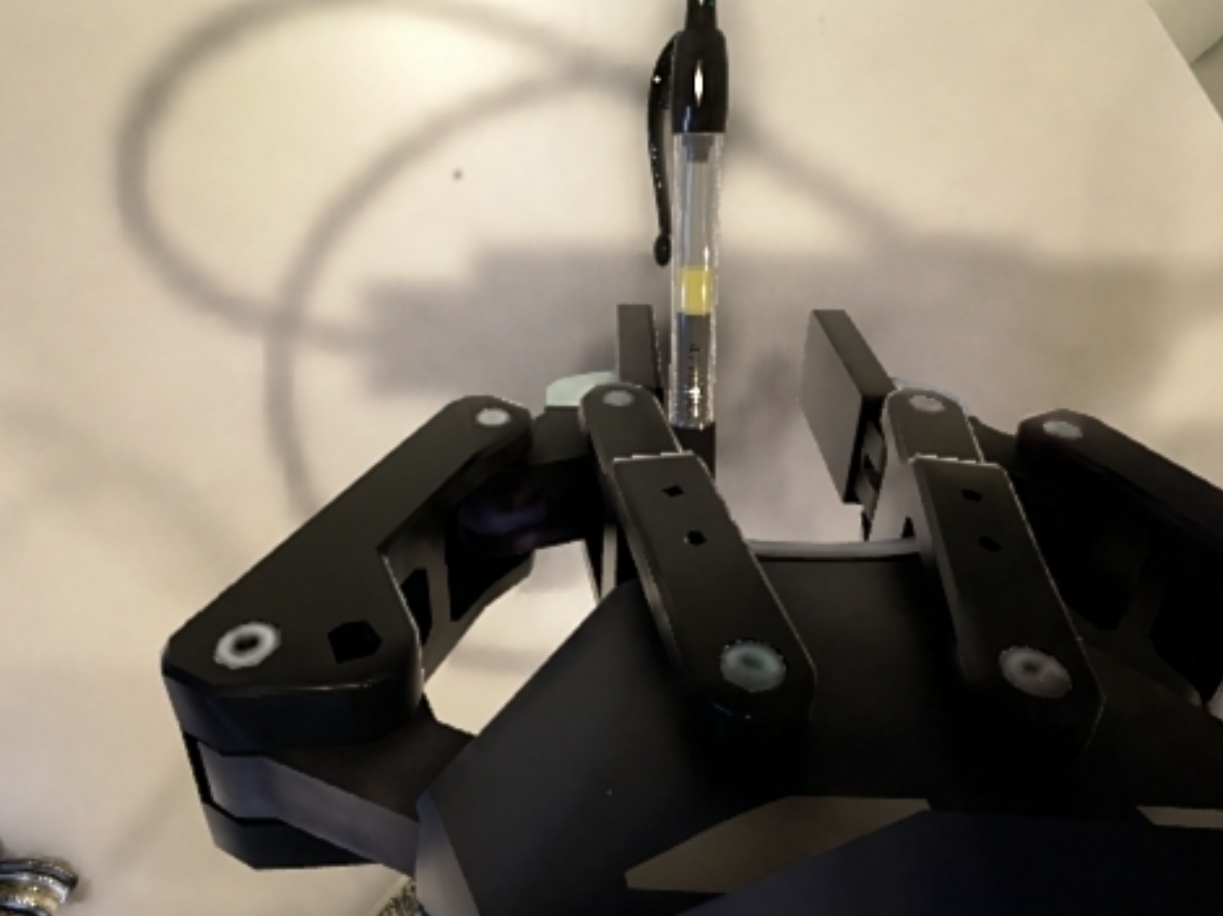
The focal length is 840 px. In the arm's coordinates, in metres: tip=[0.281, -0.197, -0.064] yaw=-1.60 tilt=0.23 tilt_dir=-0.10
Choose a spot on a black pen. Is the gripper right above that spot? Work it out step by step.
Black pen: pixel (693, 81)
Where the gripper would land: (716, 340)
Error right in the image ≈ -0.010 m
Error up in the image ≈ 0.052 m
Image right, in the arm's axes = (cos(yaw), sin(yaw)) = (cos(-1.60), sin(-1.60)) = (-0.029, -1.000)
Image up, in the arm's axes = (-sin(yaw), cos(yaw)) = (1.000, -0.029)
Move = error right × image right + error up × image up = -0.010 × (-0.029, -1.000) + 0.052 × (1.000, -0.029) = (0.052, 0.008) m
New position = tip + move = (0.281, -0.197) + (0.052, 0.008) = (0.333, -0.189) m
Distance to move = √(0.052² + 0.008²) = 0.053 m
Lined up (within 0.02 m)? 0.053 ≥ 0.02, so no
